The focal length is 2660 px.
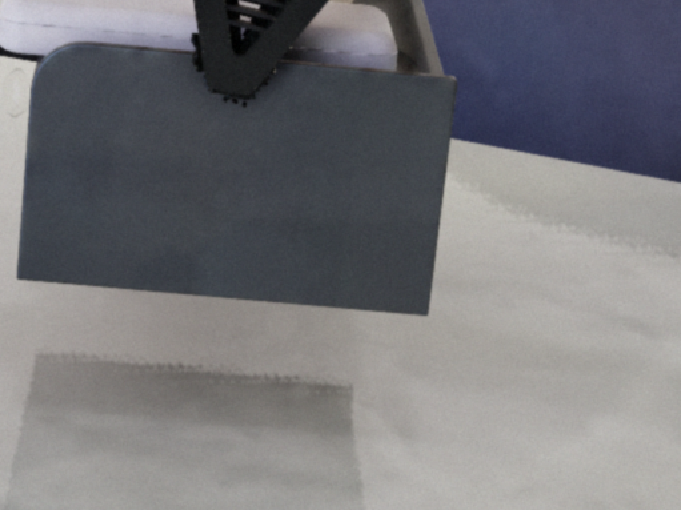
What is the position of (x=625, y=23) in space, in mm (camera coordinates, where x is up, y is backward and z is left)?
(133, -1526, -164)

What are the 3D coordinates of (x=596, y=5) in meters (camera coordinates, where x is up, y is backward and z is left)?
(0.144, -1.531, -0.147)

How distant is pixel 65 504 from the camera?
0.84 meters

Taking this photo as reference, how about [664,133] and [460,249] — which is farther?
[664,133]

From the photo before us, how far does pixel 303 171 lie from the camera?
87.4 cm

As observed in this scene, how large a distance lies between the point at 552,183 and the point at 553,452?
0.37 m

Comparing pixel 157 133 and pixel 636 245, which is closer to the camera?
pixel 157 133

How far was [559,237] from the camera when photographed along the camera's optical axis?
1.20 meters

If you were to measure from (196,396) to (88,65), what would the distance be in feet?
0.47

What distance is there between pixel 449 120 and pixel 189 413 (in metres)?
0.15

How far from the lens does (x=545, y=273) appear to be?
3.749 feet

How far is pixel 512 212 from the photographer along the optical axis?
1.23 m

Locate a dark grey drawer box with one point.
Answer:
(352,188)

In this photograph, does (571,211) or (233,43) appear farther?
(571,211)

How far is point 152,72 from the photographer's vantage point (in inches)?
33.92

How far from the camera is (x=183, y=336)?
1008mm

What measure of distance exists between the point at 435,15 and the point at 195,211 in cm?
69.5

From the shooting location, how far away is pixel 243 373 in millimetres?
976
